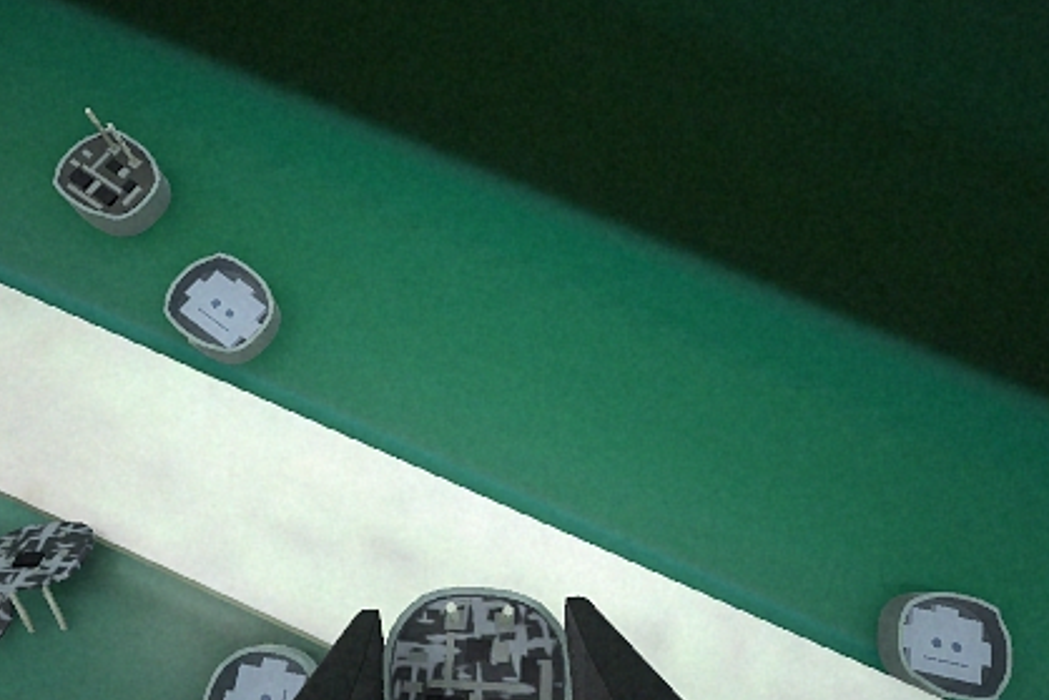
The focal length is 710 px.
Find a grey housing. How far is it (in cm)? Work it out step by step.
Pixel: (912, 623)
Endpoints: (944, 592), (944, 697)
Apparent span = 697 - 592 = 105 px
Physical span ≈ 2.6 cm
Distance = focal length * physical span / apparent span = 710 * 2.6 / 105 = 17.6 cm
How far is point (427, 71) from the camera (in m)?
0.228
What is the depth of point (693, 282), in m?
0.213
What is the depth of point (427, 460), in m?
0.195
